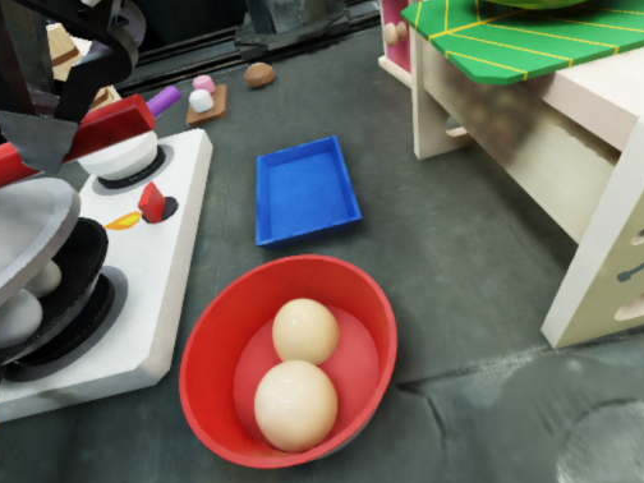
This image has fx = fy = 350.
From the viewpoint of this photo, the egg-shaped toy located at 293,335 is 0.191 metres away.
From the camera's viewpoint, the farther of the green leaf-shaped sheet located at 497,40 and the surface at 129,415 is the surface at 129,415.
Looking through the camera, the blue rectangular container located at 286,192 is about 0.324 metres away.
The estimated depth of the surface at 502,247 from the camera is 0.230 metres.
